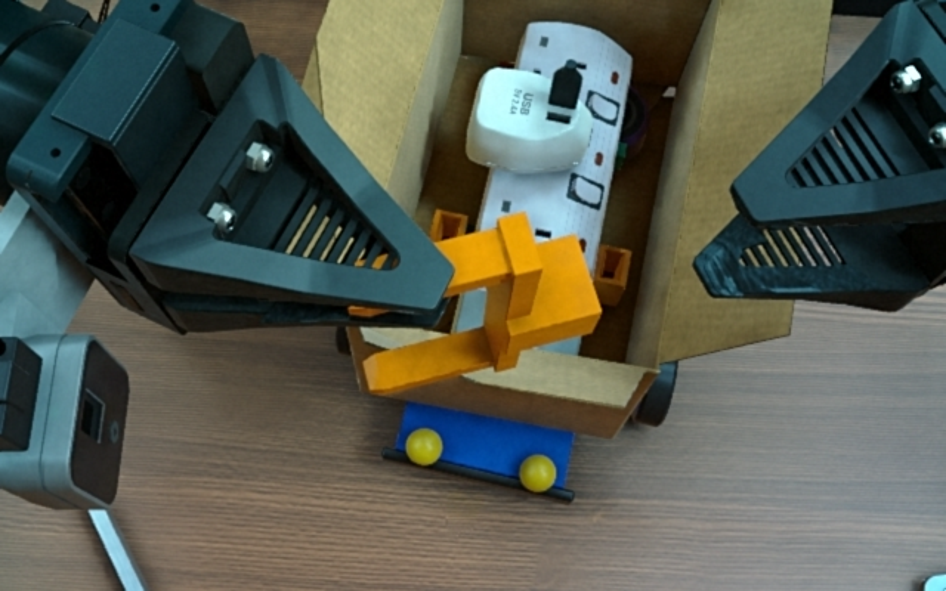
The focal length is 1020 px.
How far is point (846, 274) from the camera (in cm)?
35.0
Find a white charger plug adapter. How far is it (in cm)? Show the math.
Pixel: (532, 136)
Opposite edges: (468, 127), (589, 112)
Apparent size = √((589 - 468)² + (127 - 112)²) = 122 px
Physical size ≈ 6.4 cm
Depth = focal length · physical size / apparent size = 1020 · 6.4 / 122 = 53.5 cm
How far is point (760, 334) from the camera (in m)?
0.438
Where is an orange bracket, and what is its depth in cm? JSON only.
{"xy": [526, 312], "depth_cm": 31.8}
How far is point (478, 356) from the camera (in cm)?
37.1
